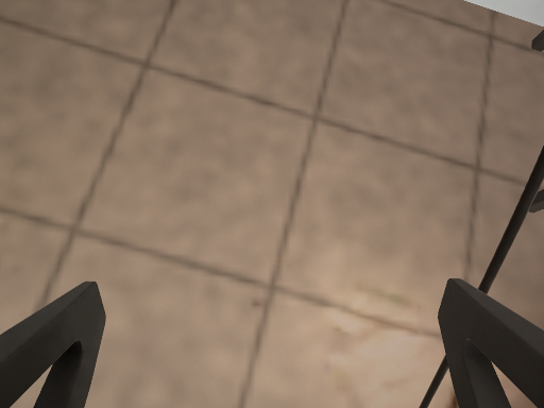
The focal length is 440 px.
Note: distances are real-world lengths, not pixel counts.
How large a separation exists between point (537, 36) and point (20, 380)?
4.671ft

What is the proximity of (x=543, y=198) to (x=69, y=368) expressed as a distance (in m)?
1.080

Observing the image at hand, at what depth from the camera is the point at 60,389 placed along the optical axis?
0.100 metres

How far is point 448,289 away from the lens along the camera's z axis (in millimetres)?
110

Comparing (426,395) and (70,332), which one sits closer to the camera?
(70,332)

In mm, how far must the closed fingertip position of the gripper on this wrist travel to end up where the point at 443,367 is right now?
374

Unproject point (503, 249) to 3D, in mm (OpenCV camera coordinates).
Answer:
(165, 32, 314)

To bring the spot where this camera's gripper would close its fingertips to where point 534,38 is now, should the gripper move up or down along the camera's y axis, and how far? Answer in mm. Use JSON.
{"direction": "up", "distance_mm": 472}

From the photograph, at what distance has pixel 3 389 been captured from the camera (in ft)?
0.249

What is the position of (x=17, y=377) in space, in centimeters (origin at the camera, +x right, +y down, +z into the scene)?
(-4.6, 3.1, 7.9)

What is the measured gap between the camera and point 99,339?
0.115m

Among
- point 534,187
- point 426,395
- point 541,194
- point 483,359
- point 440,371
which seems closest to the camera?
point 483,359

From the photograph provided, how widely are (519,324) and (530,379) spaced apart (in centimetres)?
1.1

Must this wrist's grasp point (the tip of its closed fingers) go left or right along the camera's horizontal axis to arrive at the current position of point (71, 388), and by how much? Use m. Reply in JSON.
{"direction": "left", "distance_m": 0.045}

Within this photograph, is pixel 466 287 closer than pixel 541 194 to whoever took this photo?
Yes

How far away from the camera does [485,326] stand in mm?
91

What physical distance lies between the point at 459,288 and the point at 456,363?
1.8 cm

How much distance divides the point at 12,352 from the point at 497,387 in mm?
99

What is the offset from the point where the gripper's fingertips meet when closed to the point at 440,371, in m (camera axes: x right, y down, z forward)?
(0.165, 0.139, 0.315)

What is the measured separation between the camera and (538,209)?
101.1 cm

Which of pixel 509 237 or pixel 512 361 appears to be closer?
pixel 512 361

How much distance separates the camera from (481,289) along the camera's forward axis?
345 mm

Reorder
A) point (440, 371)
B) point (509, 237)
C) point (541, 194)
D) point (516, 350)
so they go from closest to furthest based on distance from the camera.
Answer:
point (516, 350)
point (509, 237)
point (440, 371)
point (541, 194)

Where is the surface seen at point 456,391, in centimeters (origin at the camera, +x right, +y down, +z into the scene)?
(4.4, 4.5, 10.5)

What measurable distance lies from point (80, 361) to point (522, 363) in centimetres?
9.4

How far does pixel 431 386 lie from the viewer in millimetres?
452

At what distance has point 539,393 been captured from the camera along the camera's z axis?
74 millimetres
